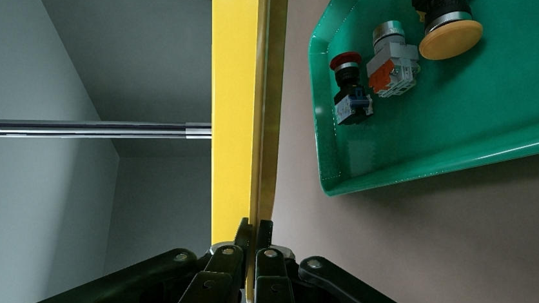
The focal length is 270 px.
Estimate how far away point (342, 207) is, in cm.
39.9
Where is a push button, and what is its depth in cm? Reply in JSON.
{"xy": [345, 102], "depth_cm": 31.3}
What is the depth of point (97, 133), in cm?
87.0
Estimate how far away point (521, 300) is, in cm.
17.3
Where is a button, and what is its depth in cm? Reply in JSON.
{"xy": [445, 24], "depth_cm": 18.5}
